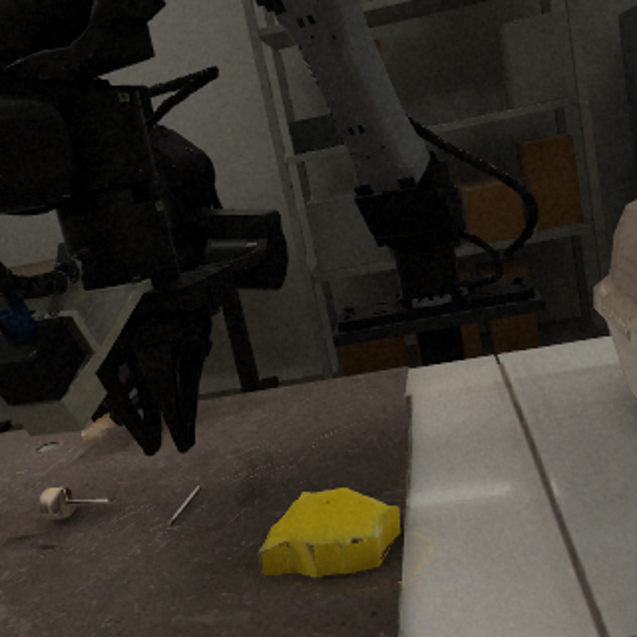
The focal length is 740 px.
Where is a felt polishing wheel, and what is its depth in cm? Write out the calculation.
Position in the image: (52, 498)
Opposite edges: (38, 503), (109, 503)
Size in pixels = 109 - 38 = 71 px
Physical size: about 4.7 cm
Distance from the camera = focal length * physical size / size in pixels = 740 * 4.7 / 71 = 49.0 cm
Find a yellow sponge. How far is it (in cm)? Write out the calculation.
Position in the image: (345, 522)
Opposite edges: (269, 532), (400, 532)
Size in pixels = 400 - 269 = 131 px
Physical size: about 6.5 cm
Distance from the camera = focal length * physical size / size in pixels = 740 * 6.5 / 131 = 36.7 cm
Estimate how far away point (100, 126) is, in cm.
37.3
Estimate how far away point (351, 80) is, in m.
0.615
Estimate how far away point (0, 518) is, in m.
0.494
